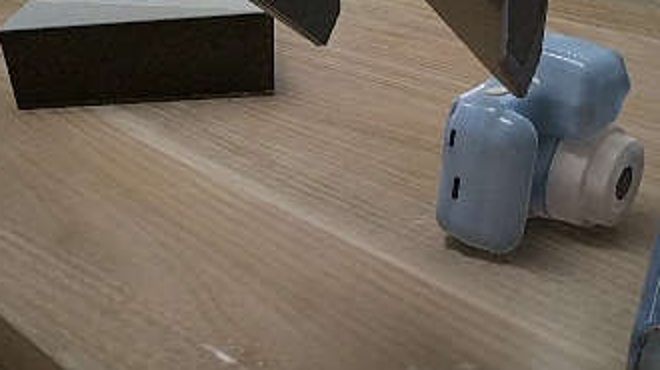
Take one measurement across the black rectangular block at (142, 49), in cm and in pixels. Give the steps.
Physical size ≈ 11.9 cm
Endpoints: (4, 56), (273, 43)
Size in pixels = sqrt((273 - 4)^2 + (56 - 43)^2) = 269 px
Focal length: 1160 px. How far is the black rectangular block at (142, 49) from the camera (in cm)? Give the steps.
Depth = focal length * physical size / size in pixels = 1160 * 11.9 / 269 = 51.3 cm
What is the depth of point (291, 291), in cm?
35.0
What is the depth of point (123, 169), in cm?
44.9
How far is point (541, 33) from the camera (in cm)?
27.4
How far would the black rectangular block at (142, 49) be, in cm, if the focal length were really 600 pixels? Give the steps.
Depth = focal length * physical size / size in pixels = 600 * 11.9 / 269 = 26.5 cm
